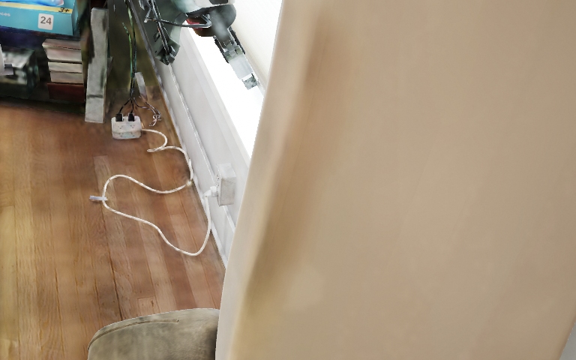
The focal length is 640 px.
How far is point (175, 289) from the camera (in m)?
1.864
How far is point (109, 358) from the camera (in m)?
0.840
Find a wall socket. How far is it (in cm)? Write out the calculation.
Location: (227, 195)
Endpoints: (225, 163), (225, 205)
Apparent span = 205 − 163 = 42 px
Real span ≈ 12.1 cm
Depth = focal length × real span / apparent span = 640 × 12.1 / 42 = 184.4 cm
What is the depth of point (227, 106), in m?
1.224
